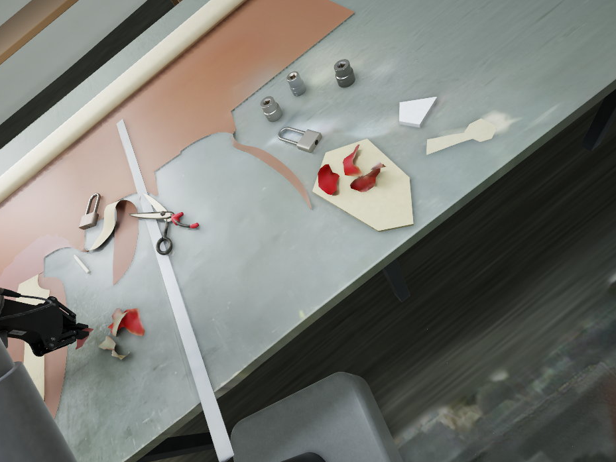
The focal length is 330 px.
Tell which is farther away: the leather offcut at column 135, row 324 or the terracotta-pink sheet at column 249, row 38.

The terracotta-pink sheet is further.

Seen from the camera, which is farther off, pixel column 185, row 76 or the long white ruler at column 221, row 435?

Pixel column 185, row 76 is deeper.

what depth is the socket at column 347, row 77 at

It's roughly 713 millimetres from the lens.

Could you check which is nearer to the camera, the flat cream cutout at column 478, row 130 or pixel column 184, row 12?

Looks like the flat cream cutout at column 478, row 130.

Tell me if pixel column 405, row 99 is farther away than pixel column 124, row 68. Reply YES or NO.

NO

